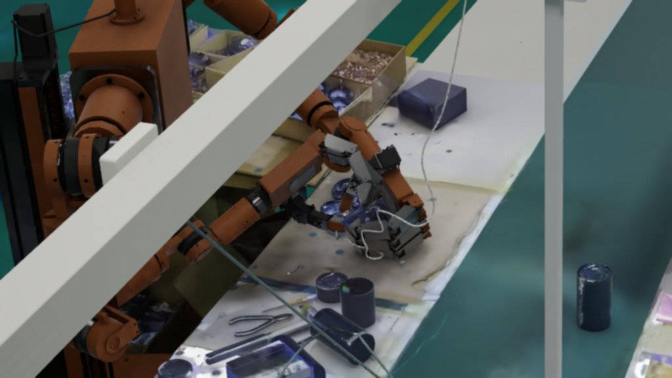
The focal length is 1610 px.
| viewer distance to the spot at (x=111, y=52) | 2.9 metres |
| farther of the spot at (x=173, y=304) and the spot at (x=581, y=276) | The spot at (x=173, y=304) |
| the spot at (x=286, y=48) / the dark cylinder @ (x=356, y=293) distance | 1.2 metres |
